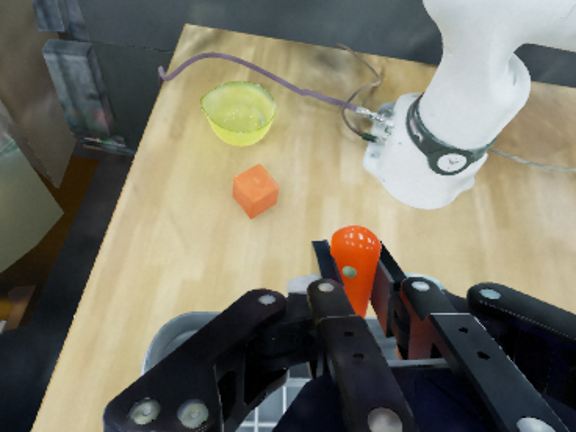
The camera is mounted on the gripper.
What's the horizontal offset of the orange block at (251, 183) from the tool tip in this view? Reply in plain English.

Lining my fingers up with the orange block at (251, 183) takes a sideways move of 0.052 metres to the left.

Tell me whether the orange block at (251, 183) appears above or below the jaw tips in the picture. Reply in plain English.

The orange block at (251, 183) appears above the jaw tips in the picture.

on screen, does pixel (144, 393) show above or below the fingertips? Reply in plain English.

Pixel (144, 393) appears below the fingertips in the image.

